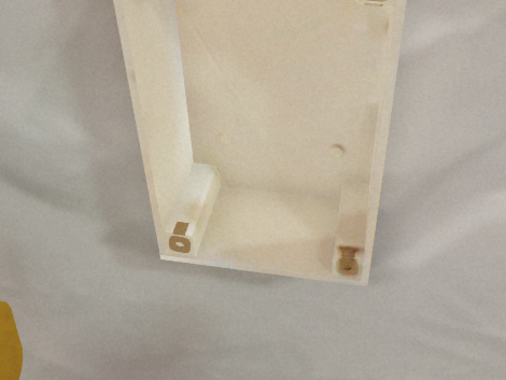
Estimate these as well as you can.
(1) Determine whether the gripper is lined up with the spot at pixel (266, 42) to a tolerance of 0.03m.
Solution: yes
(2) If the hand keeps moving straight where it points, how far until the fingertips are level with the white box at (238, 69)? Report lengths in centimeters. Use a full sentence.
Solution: Looking down the gripper's axis, the fingertips are behind the white box at (238, 69) by 11.4cm.
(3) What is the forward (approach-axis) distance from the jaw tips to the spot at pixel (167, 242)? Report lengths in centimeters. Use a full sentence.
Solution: Along where the gripper points, the separation between its tips and the spot at pixel (167, 242) is 9.3cm.
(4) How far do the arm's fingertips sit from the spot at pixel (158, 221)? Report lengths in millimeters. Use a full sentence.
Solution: Measured from the fingertips, the spot at pixel (158, 221) is 114mm away.
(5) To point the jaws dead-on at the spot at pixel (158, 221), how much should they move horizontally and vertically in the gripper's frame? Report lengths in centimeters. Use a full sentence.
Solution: Aligning the claw with the spot at pixel (158, 221) in the tool frame takes 5.2cm left and 4.8cm down.
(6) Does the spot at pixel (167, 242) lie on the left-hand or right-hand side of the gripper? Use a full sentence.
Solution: To line up with the spot at pixel (167, 242), the gripper must shift left.
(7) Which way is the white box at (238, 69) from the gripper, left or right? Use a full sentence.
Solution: The side of the gripper that the white box at (238, 69) is on is the left.
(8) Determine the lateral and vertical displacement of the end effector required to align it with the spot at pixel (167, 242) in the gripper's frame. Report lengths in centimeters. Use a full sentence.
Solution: The sideways and vertical offset from the gripper's axis to the spot at pixel (167, 242) is 5.1cm left and 5.9cm down.
